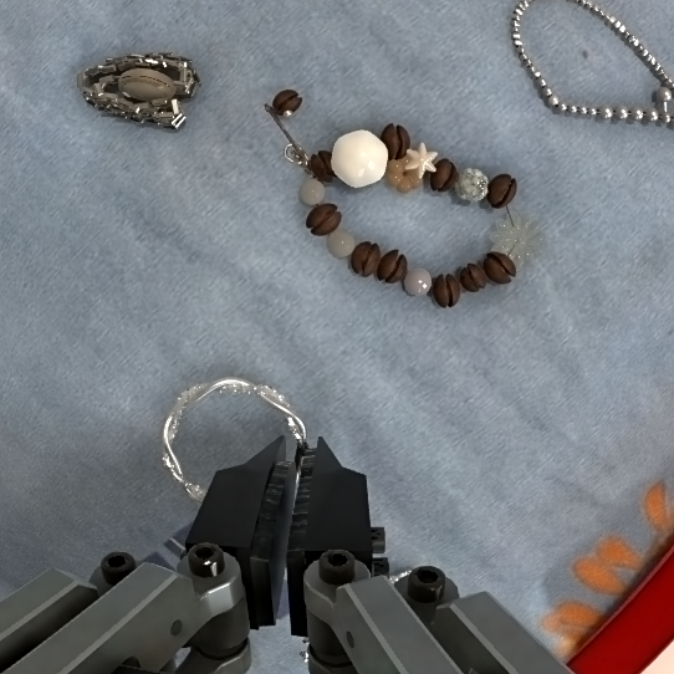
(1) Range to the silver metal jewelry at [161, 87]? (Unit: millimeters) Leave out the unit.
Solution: 153
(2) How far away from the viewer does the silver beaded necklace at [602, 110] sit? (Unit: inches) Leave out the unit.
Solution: 5.9
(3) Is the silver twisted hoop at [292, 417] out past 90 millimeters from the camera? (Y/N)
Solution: Y.
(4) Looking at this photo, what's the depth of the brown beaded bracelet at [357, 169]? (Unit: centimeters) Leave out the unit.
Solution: 15.1
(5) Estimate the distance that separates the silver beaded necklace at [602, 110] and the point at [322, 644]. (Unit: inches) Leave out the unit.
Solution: 6.7
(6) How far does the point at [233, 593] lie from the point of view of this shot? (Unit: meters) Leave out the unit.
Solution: 0.073
